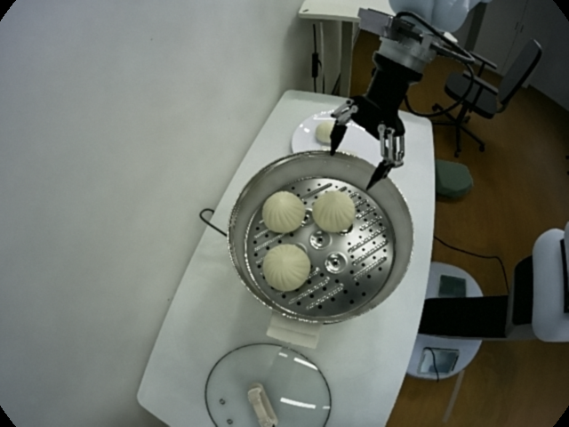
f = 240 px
The spot at pixel (329, 28) is at a depth of 126.7 centimeters.
Looking through the camera, the steamed baozi at (284, 220) is about 40.1 centimeters away.
Of the two, the spot at pixel (366, 243) and the spot at pixel (455, 85), the farther is the spot at pixel (455, 85).
In this image, the depth of the spot at pixel (116, 358) is roughly 36.3 centimeters.
In camera coordinates, the spot at pixel (258, 260) has a depth of 41.3 centimeters.
Checking the spot at pixel (82, 85) against the spot at pixel (383, 222), the farther from the camera turns out to be the spot at pixel (383, 222).
